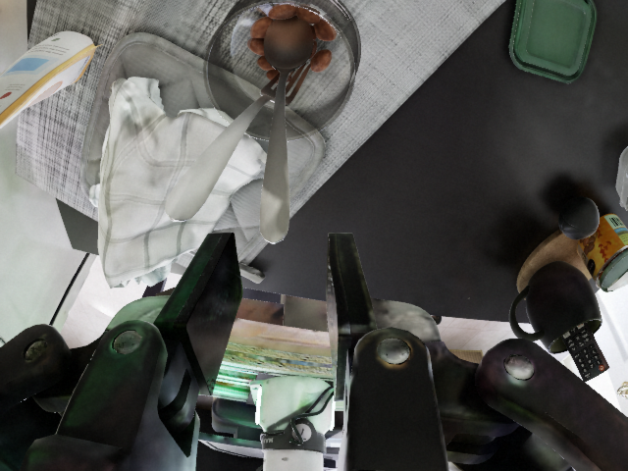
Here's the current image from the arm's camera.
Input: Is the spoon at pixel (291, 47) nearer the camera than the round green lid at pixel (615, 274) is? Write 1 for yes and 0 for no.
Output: 1
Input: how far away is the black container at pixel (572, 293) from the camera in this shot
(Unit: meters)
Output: 0.31 metres
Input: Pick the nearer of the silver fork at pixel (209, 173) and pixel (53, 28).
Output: the silver fork at pixel (209, 173)
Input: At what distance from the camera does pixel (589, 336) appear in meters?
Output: 0.31 metres
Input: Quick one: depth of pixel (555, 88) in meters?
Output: 0.22 metres
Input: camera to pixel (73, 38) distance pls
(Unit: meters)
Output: 0.18 metres
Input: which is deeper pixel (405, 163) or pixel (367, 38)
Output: pixel (405, 163)
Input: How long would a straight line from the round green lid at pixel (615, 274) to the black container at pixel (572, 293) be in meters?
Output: 0.08 metres
